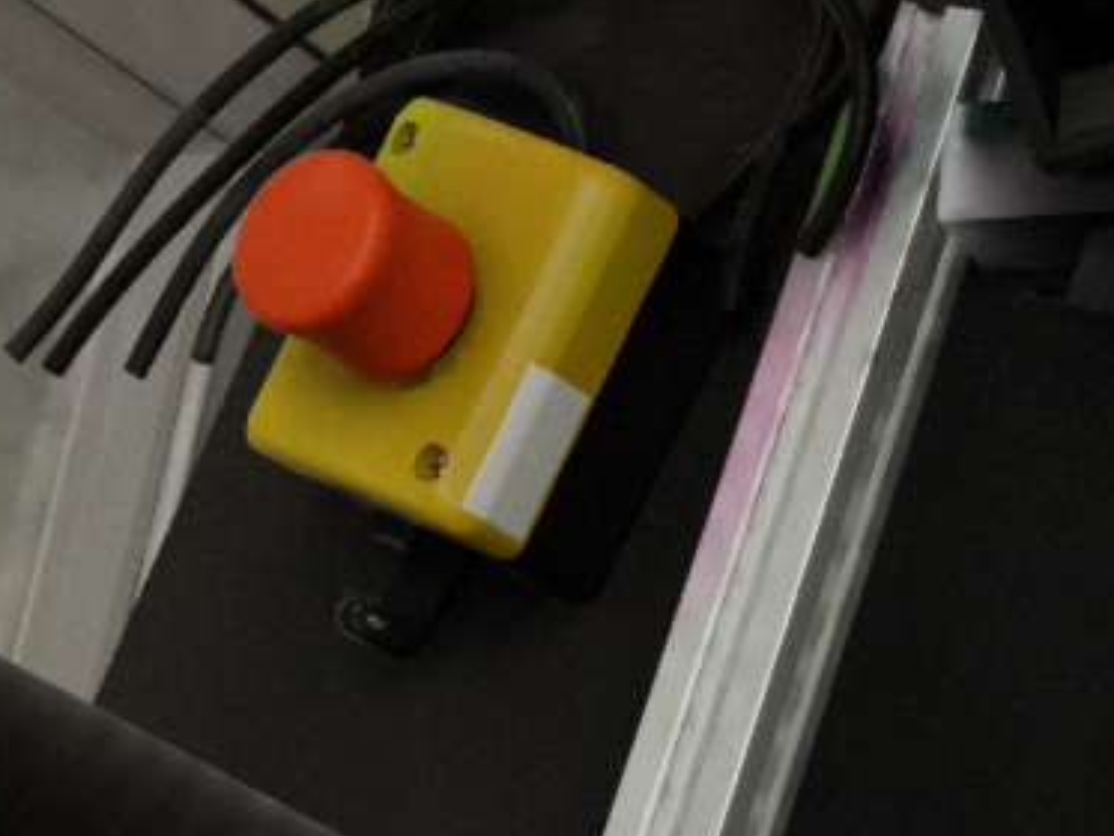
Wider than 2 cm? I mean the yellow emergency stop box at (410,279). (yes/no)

Yes

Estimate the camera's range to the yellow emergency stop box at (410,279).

Around 95.8 cm

